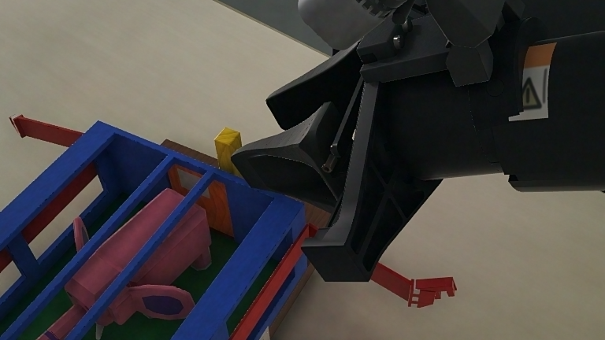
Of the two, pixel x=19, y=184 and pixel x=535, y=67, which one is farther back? pixel x=19, y=184
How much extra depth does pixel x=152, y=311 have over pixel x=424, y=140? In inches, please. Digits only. 3.2
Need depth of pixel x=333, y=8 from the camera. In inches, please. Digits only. 7.8
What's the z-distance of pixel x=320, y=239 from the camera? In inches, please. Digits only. 9.3
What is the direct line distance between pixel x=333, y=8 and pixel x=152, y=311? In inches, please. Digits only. 7.9
